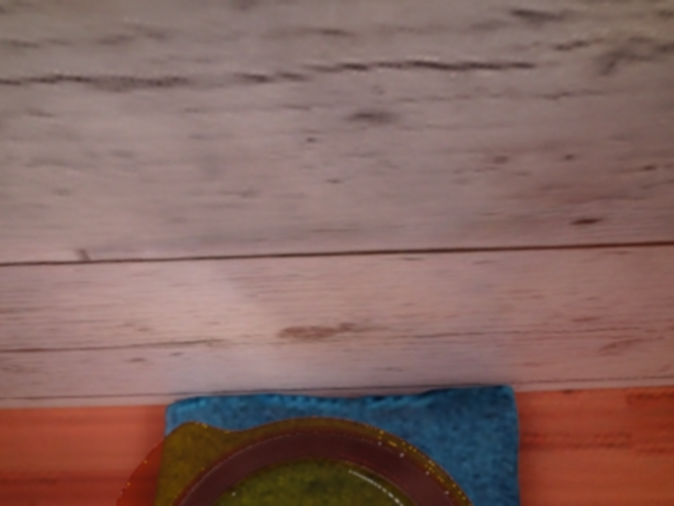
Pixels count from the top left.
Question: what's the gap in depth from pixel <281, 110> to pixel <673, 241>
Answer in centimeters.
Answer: 4.5 cm.

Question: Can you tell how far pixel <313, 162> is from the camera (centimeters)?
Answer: 10.2 cm.

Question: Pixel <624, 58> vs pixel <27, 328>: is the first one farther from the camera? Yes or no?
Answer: No.

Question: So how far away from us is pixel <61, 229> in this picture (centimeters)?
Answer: 11.8 cm.

